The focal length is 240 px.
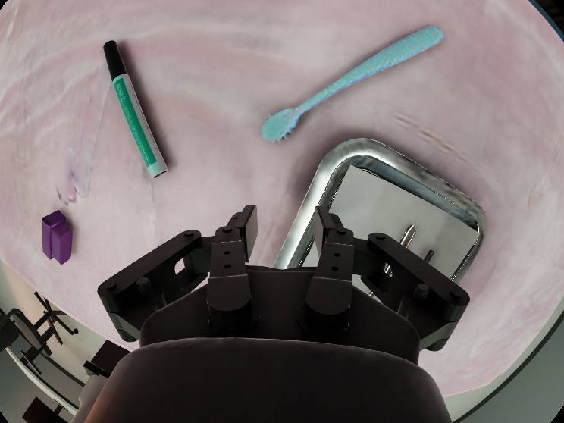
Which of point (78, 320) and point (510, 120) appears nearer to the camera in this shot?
point (510, 120)

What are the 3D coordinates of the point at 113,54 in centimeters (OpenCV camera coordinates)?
(-14.9, -13.9, 14.0)

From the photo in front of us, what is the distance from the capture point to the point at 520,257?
7.73 inches

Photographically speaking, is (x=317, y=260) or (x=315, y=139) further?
(x=317, y=260)

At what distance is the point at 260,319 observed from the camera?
2.44 inches

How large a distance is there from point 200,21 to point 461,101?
23.3 centimetres

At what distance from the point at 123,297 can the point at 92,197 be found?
8.27 inches

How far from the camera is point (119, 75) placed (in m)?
0.146

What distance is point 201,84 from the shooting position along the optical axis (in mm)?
163

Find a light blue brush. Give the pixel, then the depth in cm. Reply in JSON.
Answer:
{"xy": [416, 44], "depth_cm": 13.1}

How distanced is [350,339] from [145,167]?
210mm

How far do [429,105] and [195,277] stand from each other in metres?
0.209

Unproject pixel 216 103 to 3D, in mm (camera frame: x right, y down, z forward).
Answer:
(-51, -85, 168)

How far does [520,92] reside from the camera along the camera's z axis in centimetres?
13.5

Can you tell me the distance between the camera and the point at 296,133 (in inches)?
6.83

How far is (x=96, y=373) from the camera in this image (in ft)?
1.135

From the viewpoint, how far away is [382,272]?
108mm

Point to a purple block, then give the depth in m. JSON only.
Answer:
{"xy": [57, 228], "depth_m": 0.197}
